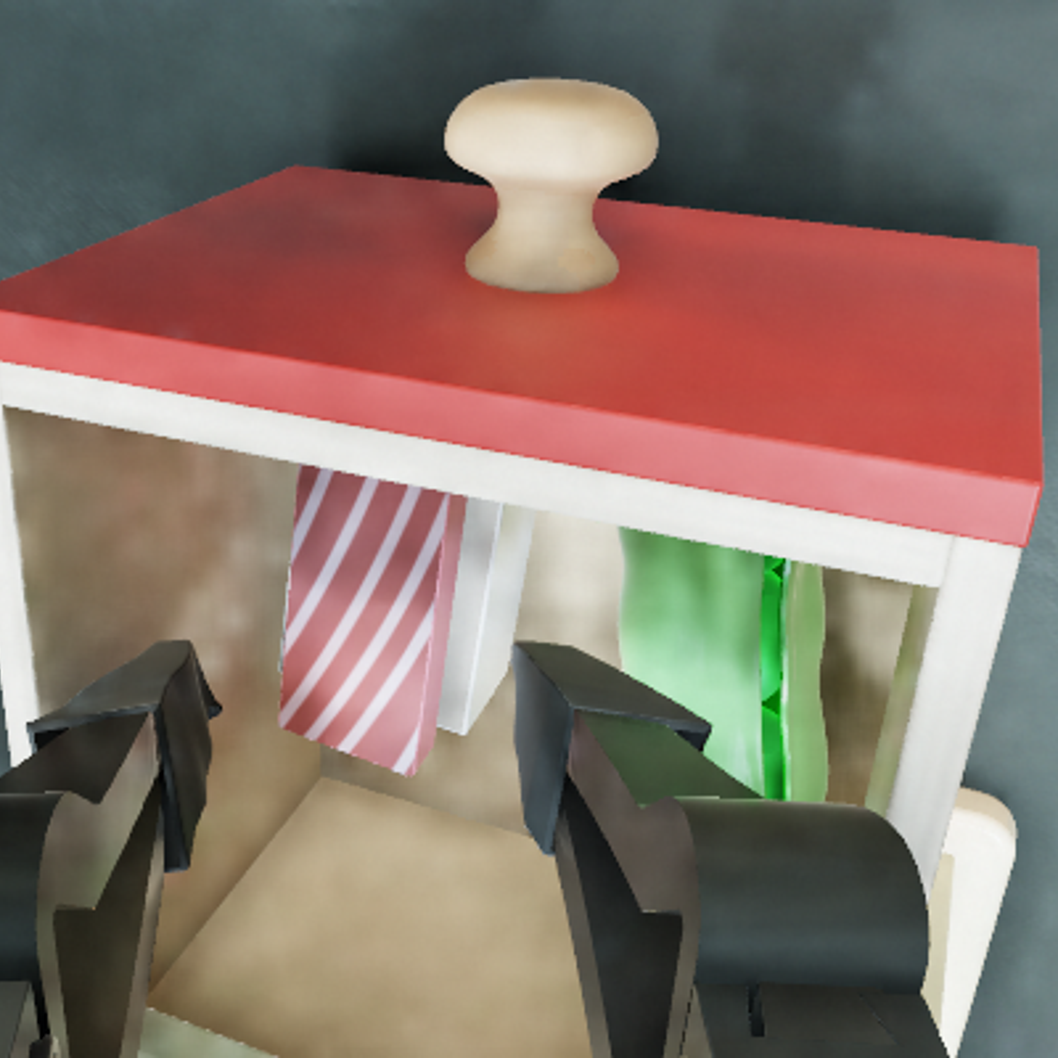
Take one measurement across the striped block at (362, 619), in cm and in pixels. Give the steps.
Actual size ≈ 2.6 cm
Edges: (288, 609), (448, 631)
Size in the image = √((448 − 288)² + (631 − 609)²) = 162 px
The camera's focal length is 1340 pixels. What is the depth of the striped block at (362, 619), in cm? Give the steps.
Depth = focal length × actual size ÷ size in the image = 1340 × 2.6 ÷ 162 = 21.5 cm
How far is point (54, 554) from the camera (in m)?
0.170
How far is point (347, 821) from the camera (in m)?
0.260
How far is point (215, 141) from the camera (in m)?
0.240
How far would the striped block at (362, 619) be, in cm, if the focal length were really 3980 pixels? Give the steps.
Depth = focal length × actual size ÷ size in the image = 3980 × 2.6 ÷ 162 = 63.9 cm
